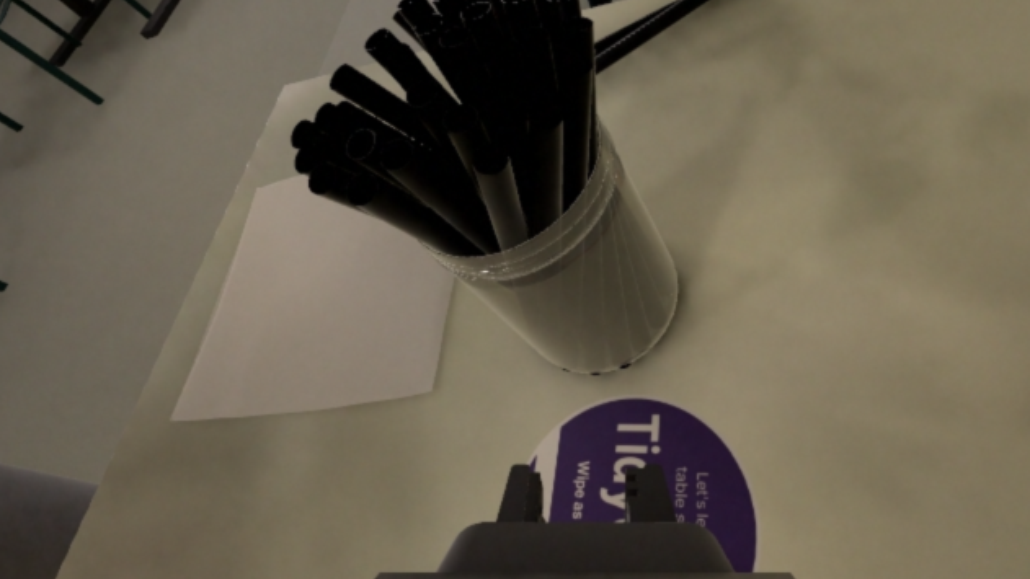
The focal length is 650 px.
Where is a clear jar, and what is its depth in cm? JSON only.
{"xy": [590, 307], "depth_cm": 29.2}
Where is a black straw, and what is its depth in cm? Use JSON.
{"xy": [500, 199], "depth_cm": 21.2}
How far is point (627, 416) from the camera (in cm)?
33.6
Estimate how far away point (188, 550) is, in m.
0.387
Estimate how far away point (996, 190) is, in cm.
33.2
